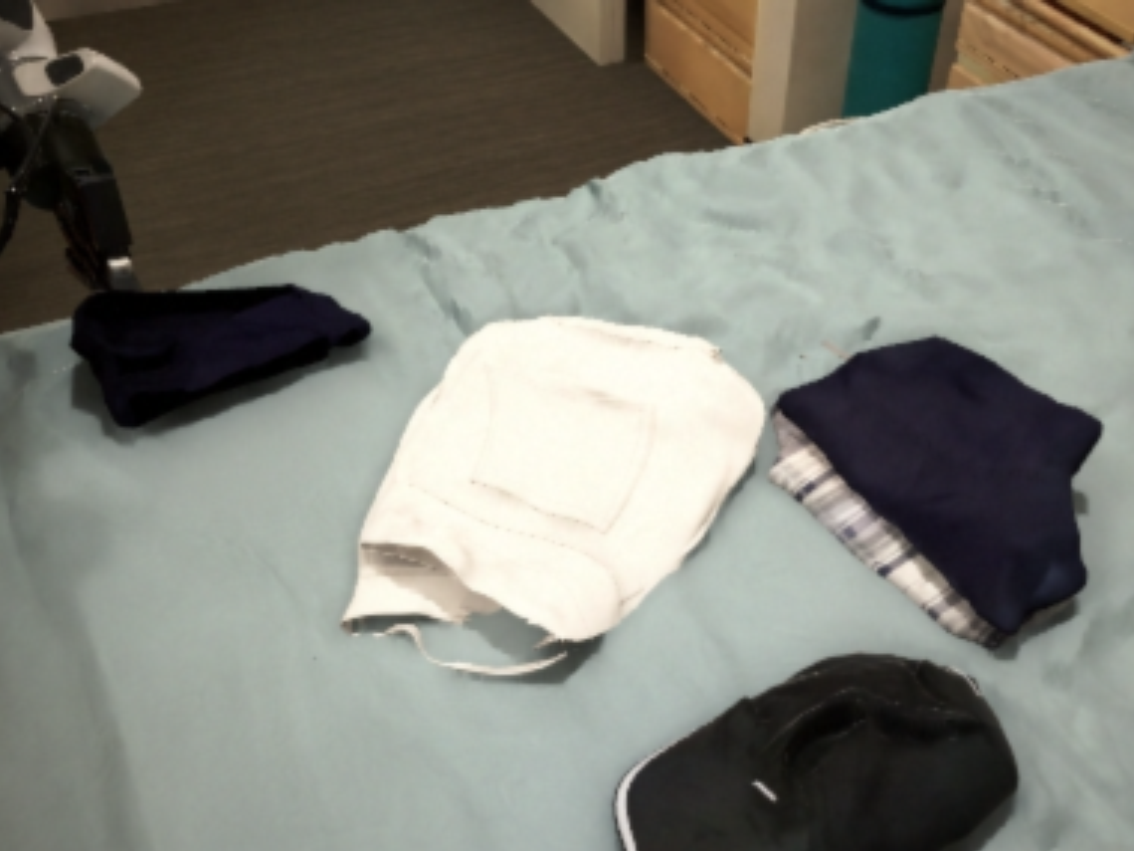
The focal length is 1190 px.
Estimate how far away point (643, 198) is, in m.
1.251
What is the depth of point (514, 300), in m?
1.114
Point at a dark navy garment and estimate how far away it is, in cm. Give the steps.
Position in the image: (264, 329)
Edges: (93, 368), (309, 290)
Size in pixels = sqrt((309 - 93)**2 + (368 - 290)**2) = 230 px
Real size ~ 19.0 cm
Distance from the camera = focal length * real size / size in pixels = 1190 * 19.0 / 230 = 98.3 cm
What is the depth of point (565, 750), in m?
0.771
